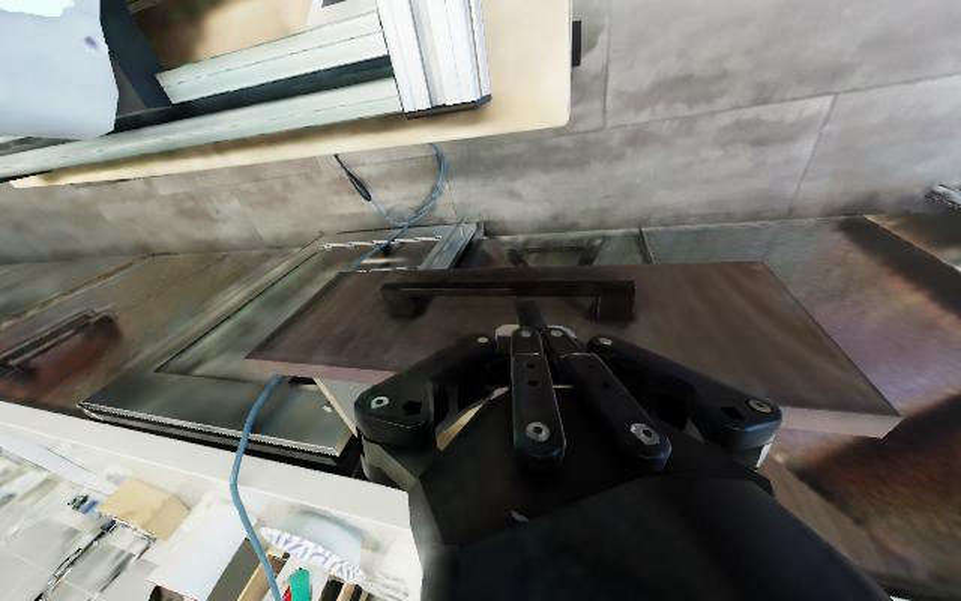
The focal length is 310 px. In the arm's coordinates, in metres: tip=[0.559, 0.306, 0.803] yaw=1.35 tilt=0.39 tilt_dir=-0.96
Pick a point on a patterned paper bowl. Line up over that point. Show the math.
Patterned paper bowl: at (343, 544)
Where the gripper would land: (567, 113)
Gap right in the image ≈ -0.170 m
Gap up in the image ≈ -0.369 m
Image right, in the arm's axes = (cos(yaw), sin(yaw)) = (cos(1.35), sin(1.35)) = (0.219, 0.976)
Image up, in the arm's axes = (-sin(yaw), cos(yaw)) = (-0.976, 0.219)
Move = gap right · image right + gap up · image up = -0.170 · (0.219, 0.976) + (-0.369) · (-0.976, 0.219) = (0.323, -0.247) m
Goal = tip + move = (0.559, 0.306) + (0.323, -0.247) = (0.882, 0.059) m
Distance to move = √(0.323² + (-0.247)²) = 0.407 m
Lined up already (within 0.02 m)? 0.407 ≥ 0.02, so no
